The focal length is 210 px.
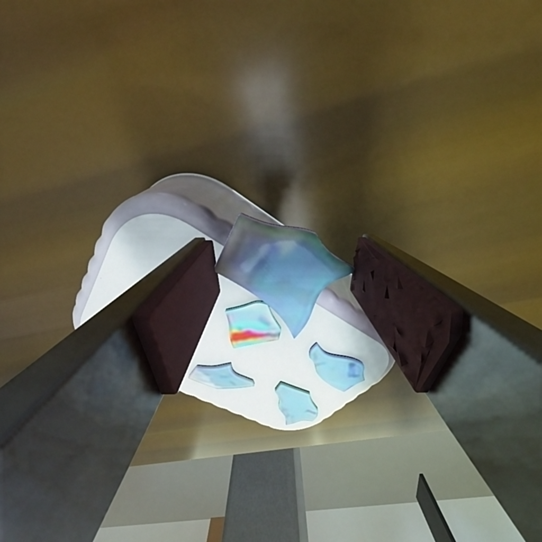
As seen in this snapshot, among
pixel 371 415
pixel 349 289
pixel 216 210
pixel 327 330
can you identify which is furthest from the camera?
pixel 371 415

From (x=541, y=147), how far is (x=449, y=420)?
23.2 cm

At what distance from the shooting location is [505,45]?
0.13 meters

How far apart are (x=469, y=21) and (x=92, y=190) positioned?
277 millimetres

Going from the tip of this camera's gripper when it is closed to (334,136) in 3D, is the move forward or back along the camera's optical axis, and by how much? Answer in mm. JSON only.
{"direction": "forward", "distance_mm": 73}

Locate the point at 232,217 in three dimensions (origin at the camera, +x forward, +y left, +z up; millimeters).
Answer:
(130, 24, 33)

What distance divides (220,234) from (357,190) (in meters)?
0.12

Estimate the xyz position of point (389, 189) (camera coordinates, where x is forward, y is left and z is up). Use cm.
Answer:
(16.7, -9.3, 6.5)

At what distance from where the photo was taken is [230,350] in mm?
155

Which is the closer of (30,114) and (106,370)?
(106,370)

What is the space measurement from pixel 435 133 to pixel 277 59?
120 mm

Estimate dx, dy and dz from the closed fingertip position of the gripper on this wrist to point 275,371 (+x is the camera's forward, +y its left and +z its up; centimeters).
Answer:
(8.7, 0.1, -8.1)

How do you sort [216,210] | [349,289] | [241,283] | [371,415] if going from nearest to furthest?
[241,283] → [216,210] → [349,289] → [371,415]

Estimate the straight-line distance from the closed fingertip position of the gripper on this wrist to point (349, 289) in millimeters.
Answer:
109

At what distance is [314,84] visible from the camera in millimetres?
139

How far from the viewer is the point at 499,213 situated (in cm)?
17.4

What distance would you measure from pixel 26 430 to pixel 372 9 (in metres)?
0.21

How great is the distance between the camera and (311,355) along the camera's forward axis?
0.15m

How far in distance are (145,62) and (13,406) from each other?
193 millimetres

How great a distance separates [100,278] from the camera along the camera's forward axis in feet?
0.42

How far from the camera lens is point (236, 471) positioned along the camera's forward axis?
45.3 cm

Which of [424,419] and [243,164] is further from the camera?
[424,419]

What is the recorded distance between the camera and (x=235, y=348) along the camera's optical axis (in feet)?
0.49

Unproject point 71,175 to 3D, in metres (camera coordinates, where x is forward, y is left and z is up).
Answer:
(0.164, 0.155, 0.074)

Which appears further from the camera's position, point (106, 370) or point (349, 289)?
point (349, 289)

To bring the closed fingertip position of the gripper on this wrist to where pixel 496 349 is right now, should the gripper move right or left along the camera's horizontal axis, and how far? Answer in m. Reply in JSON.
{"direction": "right", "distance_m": 0.027}

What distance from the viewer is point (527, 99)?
141mm
